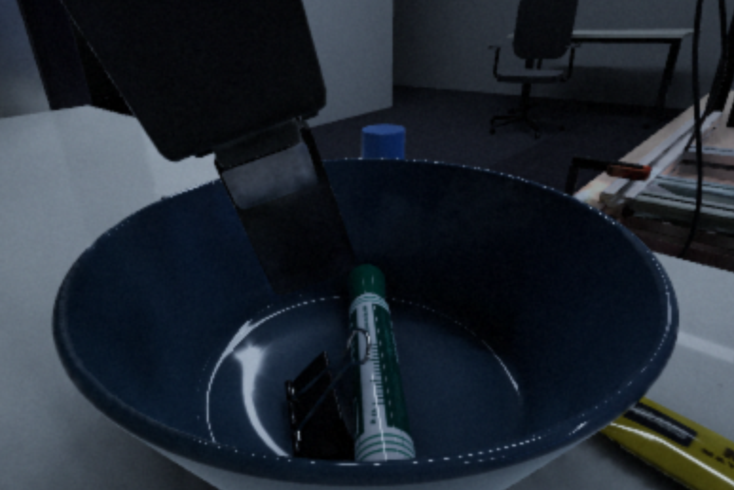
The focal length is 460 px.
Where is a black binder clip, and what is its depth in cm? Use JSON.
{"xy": [321, 405], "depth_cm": 15.0}
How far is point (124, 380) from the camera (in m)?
0.127
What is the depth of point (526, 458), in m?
0.075
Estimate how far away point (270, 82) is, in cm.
6.5
